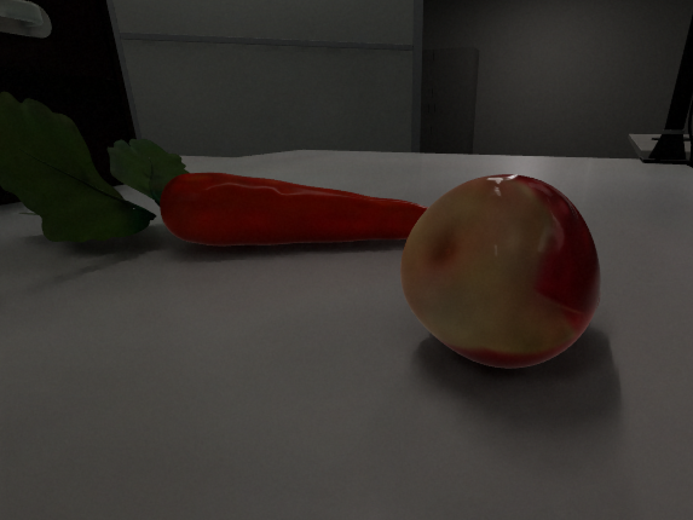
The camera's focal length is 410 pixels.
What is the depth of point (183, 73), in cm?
124.9
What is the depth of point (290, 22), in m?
1.283
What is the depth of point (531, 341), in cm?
10.7
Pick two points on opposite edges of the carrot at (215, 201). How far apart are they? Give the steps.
Actual size ≈ 16.5 cm
Edge pixels: (116, 178), (373, 239)
Size in pixels = sqrt((373 - 116)^2 + (239 - 178)^2) = 264 px
